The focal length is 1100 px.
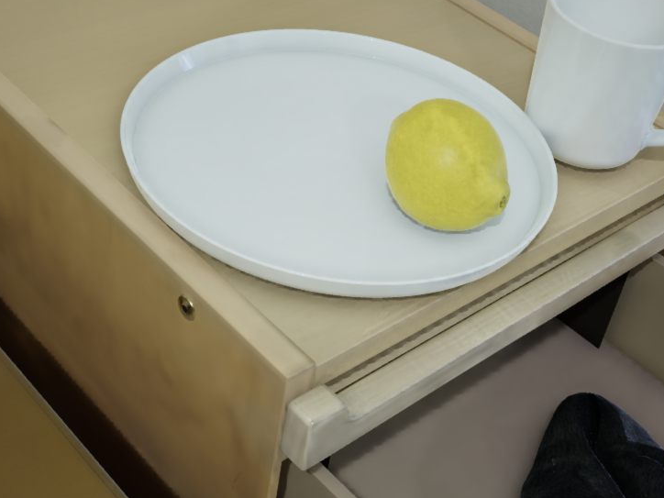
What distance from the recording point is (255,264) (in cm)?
56.5

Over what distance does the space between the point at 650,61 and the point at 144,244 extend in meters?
0.312

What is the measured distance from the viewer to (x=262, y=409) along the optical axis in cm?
55.8

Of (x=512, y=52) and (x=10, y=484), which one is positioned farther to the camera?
(x=512, y=52)

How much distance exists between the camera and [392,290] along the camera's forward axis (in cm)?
57.0

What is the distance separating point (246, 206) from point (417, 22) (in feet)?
0.942

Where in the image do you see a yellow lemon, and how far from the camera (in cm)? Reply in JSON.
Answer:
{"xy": [455, 148], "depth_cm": 58.8}

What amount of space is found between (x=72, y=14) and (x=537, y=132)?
13.19 inches

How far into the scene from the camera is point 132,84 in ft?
2.338

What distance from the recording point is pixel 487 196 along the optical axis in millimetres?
599

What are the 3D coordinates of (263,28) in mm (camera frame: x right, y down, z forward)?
(-50, -160, 795)

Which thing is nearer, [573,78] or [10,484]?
[10,484]

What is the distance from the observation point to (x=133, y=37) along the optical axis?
0.759 m

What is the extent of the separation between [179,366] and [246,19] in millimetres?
302

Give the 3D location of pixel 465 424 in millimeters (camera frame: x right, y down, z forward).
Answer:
(93, 122, 763)

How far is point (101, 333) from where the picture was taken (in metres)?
0.676

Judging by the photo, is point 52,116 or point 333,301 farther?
point 52,116

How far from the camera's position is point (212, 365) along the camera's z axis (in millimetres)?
582
